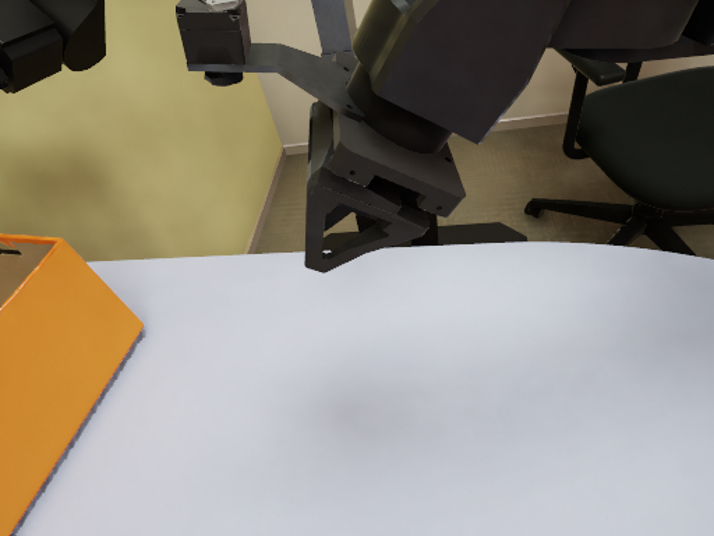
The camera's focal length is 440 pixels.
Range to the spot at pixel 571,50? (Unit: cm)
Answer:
Close to 19 centimetres.
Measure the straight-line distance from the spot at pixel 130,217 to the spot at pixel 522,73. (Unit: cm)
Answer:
approx 106 centimetres
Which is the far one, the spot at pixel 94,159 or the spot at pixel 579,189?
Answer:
That would be the spot at pixel 579,189.
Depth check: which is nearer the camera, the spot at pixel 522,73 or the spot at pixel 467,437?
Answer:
It looks like the spot at pixel 522,73 is nearer.
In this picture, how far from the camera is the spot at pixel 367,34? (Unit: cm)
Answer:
Roughly 18 centimetres from the viewpoint.
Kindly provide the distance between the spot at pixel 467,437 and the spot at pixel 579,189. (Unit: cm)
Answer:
I get 149 centimetres.
